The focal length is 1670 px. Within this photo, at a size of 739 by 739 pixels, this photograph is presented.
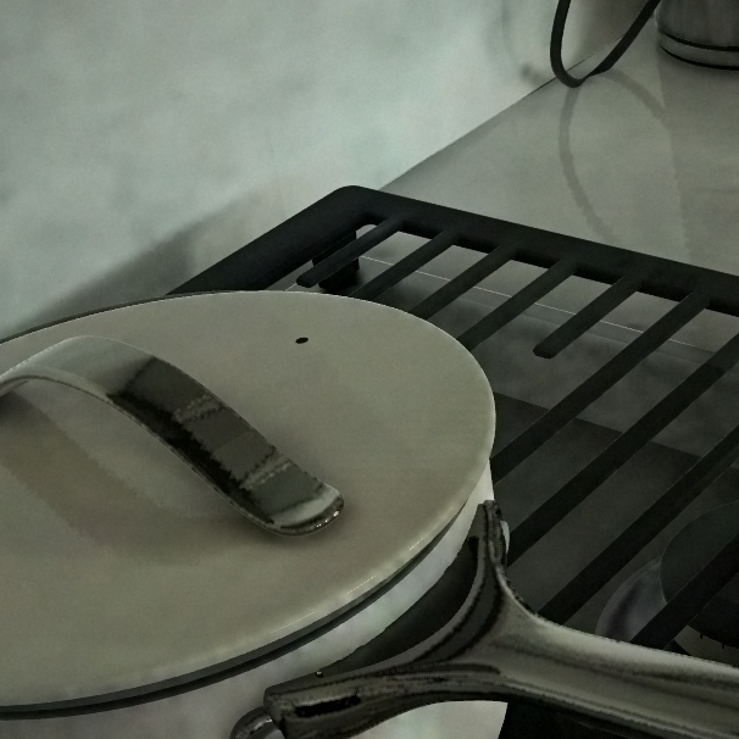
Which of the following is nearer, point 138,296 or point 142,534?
point 142,534

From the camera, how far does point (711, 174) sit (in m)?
0.923

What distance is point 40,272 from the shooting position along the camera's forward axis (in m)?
0.804

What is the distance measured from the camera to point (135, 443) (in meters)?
0.453

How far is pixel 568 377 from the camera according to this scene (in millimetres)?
777

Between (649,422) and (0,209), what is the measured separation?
12.77 inches

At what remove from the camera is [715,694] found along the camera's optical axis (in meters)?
0.344

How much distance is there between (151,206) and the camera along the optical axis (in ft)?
2.779

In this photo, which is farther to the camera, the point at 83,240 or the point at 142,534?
the point at 83,240

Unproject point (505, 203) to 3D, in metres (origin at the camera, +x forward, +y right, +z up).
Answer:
(0.932, 0.076, 0.093)

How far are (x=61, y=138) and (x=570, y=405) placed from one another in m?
0.289

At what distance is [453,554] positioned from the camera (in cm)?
41.9

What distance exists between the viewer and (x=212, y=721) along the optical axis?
1.257 feet

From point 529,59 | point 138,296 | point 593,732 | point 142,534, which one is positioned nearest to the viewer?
point 142,534

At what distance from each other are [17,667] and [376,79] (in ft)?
2.062

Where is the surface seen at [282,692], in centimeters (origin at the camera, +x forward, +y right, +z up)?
(38.3, -2.0, -7.5)

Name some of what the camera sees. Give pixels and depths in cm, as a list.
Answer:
- stovetop grate [350,205]: 85.0 cm

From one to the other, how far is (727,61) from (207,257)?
0.368 metres
